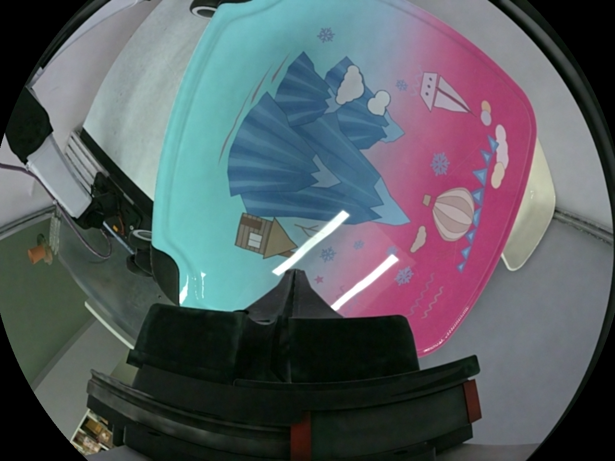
Input: Quick check: fingertips to the spot at pixel (200,65), along the approach axis, how far, in cm? Roughly is fine. Write numbers in words.
Output: eleven centimetres
Input: Is the spot at pixel (429,104) less than 40 centimetres away from the gripper tips or not?
Output: yes
Input: How far left or right of the fingertips is the spot at pixel (444,291), in cm? Roughly is fine. Write numbers in words.
Output: fifteen centimetres to the right
Input: Gripper needs to go left or right to reach the spot at pixel (200,65)?
Output: left
